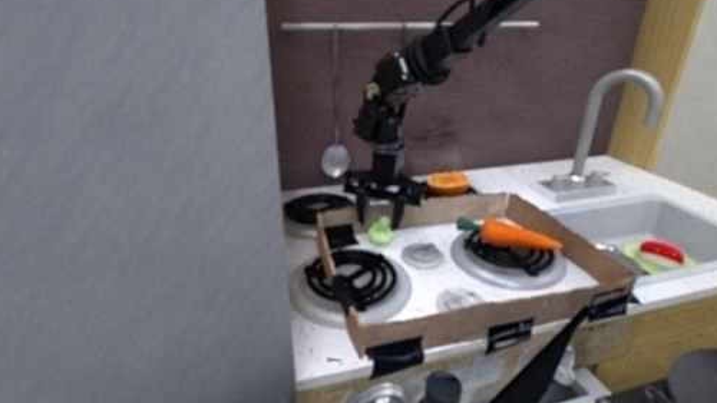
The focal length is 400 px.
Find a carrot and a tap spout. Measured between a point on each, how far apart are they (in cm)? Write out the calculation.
Carrot: at (506, 234), depth ~ 48.6 cm
Tap spout: at (656, 111), depth ~ 56.0 cm
Offset in the image plane ~ 28.5 cm
Depth offset = 56.0 - 48.6 = 7.4 cm
Distance = sqrt(offset in the image plane**2 + depth offset**2) = sqrt(28.5**2 + 7.4**2) = 29.4 cm
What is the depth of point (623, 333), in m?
0.452
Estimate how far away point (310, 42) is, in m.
0.603
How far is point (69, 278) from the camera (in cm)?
23.2
